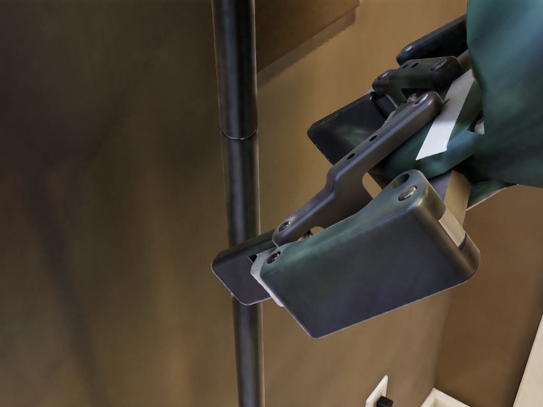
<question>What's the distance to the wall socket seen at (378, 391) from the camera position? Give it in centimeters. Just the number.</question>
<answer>129.1</answer>
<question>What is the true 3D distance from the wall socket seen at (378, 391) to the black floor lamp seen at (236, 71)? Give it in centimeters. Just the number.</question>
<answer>111.6</answer>
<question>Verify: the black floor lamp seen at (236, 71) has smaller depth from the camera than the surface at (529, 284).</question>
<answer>yep</answer>
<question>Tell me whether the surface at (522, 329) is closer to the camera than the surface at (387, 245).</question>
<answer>nope</answer>
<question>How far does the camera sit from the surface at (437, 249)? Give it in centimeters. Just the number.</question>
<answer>18.5</answer>
